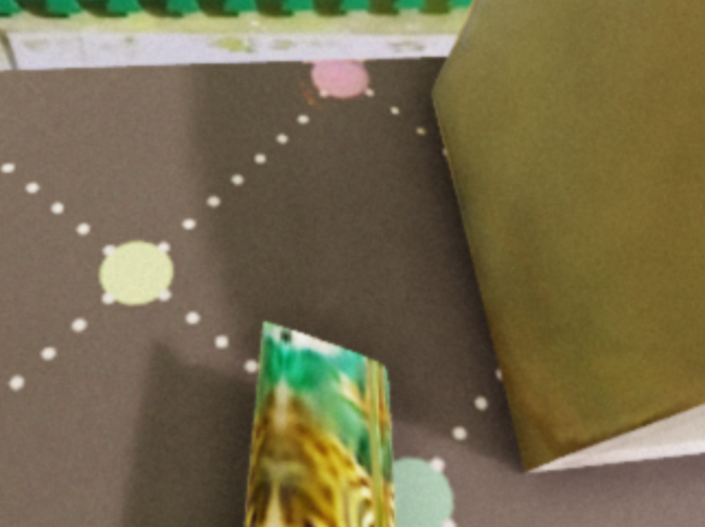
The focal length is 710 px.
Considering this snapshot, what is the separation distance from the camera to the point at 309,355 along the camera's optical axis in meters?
0.096

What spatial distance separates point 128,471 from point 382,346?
0.172 feet

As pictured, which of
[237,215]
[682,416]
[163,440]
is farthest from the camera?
[237,215]

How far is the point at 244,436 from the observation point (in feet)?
0.417

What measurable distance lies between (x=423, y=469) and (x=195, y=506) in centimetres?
4.1

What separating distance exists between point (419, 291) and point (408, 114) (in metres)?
0.047

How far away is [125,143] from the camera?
0.155 metres

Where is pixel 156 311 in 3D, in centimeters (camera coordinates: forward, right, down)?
(13.7, -3.9, 1.0)

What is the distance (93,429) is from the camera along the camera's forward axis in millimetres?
124

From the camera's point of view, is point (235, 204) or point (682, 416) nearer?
point (682, 416)

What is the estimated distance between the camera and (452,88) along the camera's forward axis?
0.159m

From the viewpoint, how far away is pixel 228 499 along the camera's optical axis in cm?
12.1

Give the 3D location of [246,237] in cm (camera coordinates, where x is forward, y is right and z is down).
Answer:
(14.7, -2.2, -0.5)

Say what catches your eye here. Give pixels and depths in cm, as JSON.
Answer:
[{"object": "green roll", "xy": [338, 431], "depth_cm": 9.1}]

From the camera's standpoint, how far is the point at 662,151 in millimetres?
86

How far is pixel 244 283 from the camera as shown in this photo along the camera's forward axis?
0.142m

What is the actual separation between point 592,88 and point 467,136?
53 mm
